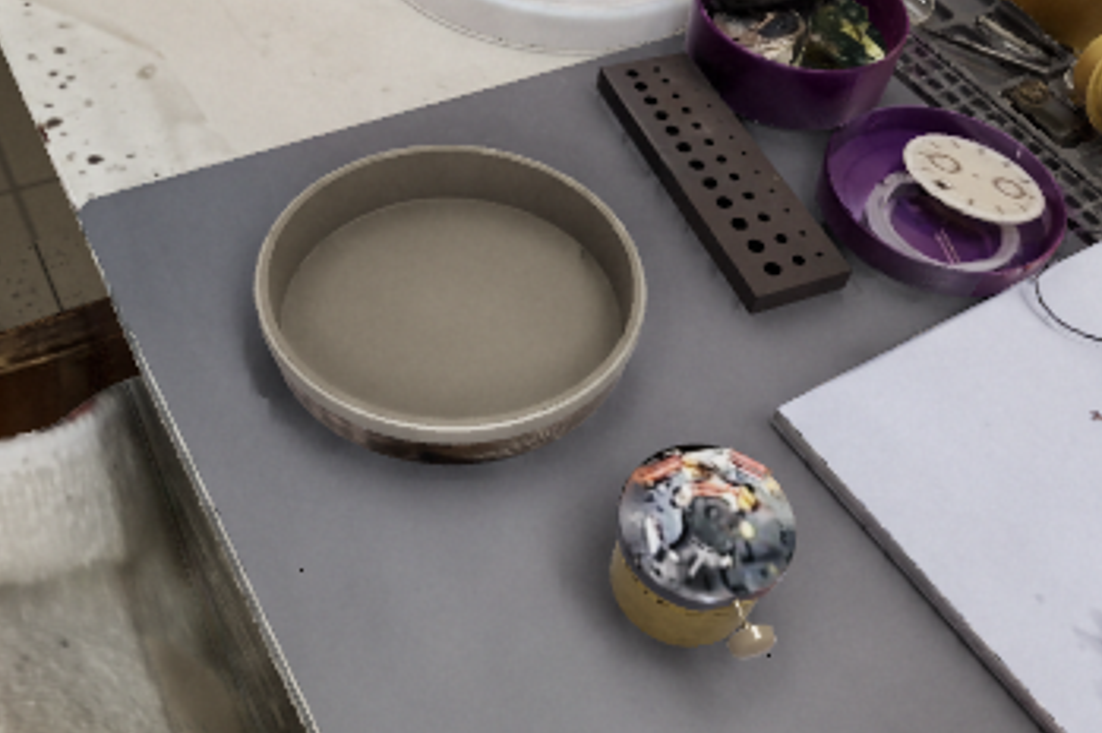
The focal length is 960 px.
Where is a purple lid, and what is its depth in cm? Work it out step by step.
Pixel: (869, 162)
Edge pixels: (827, 145), (1051, 257)
Apparent size = sqrt((1051 - 827)**2 + (257 - 145)**2) = 250 px
Physical size ~ 5.5 cm
Distance from the camera = focal length * physical size / apparent size = 960 * 5.5 / 250 = 21.1 cm
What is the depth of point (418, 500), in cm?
16.0
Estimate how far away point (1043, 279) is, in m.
0.202
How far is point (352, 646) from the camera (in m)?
0.145
